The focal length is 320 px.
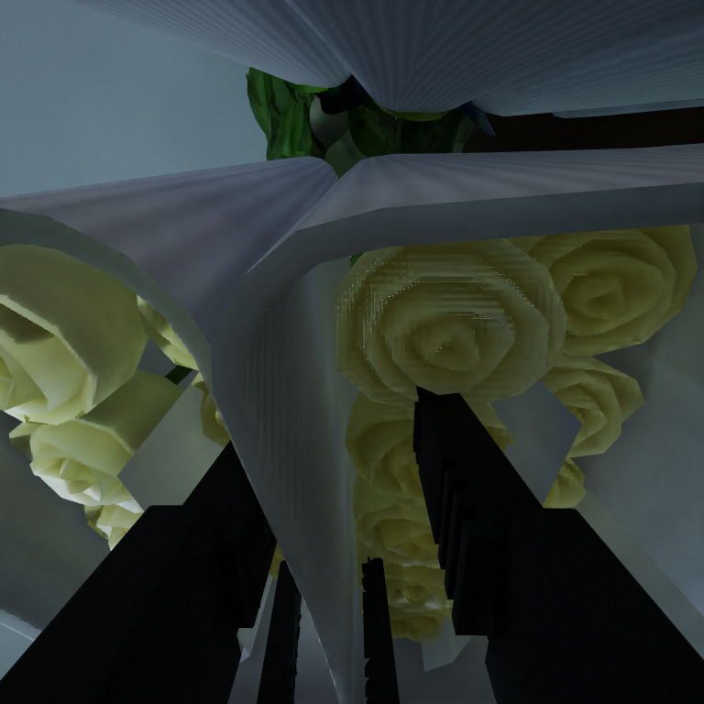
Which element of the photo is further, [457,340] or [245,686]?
[245,686]

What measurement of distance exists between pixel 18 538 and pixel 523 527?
0.126 metres

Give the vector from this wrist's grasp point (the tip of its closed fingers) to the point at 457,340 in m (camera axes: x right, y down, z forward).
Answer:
(0.016, -0.016, -0.015)

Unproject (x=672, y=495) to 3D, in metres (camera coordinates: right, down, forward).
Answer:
(0.081, 0.036, 0.082)

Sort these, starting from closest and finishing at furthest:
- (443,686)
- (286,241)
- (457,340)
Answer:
(286,241), (457,340), (443,686)

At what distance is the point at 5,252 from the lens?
0.201 ft

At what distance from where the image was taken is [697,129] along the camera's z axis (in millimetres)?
181

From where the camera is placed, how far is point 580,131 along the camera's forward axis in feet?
0.784

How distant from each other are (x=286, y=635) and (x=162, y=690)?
0.325 feet

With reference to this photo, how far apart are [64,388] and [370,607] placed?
106 mm

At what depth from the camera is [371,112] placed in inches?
8.48

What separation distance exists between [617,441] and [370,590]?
0.090 m

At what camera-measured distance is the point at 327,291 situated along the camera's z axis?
0.082m

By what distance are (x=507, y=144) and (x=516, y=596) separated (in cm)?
36.9

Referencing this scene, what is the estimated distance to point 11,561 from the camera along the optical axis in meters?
0.087

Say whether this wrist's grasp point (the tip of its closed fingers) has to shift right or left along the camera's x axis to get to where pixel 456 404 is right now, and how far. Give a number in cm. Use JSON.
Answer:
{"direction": "right", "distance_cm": 1.7}

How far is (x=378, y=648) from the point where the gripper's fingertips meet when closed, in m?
0.081

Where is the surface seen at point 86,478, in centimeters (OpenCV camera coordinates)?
(-6.6, 3.1, 8.1)

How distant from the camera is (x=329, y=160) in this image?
242 mm

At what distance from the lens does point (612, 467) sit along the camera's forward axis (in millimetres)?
99

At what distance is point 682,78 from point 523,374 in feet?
0.369

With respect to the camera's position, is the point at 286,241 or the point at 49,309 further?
the point at 49,309

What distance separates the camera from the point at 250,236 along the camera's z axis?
1.58 inches

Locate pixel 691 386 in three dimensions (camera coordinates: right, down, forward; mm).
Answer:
(77, 8, 74)

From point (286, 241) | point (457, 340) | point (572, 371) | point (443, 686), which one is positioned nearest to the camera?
point (286, 241)

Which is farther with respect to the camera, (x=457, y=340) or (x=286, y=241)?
(x=457, y=340)

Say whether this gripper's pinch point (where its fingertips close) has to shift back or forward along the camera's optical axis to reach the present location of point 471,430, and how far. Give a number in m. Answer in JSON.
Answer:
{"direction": "back", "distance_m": 0.020}
